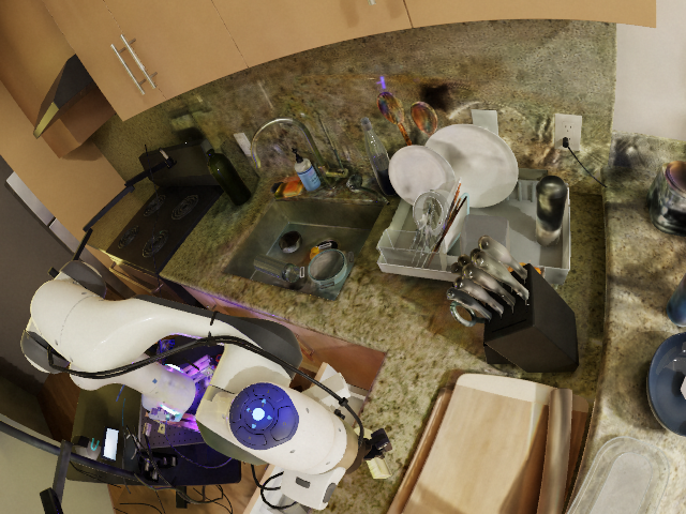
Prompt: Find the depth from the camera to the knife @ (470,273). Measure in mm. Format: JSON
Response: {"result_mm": 501}

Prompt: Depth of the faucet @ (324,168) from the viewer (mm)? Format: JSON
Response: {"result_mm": 1226}

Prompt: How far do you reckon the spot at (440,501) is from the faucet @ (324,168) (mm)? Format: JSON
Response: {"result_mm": 1081}

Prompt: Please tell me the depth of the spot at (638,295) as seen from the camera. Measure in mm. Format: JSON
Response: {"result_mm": 517}

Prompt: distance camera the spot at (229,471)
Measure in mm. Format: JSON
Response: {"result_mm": 824}

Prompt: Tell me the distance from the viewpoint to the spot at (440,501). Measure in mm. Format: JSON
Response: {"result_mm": 507}

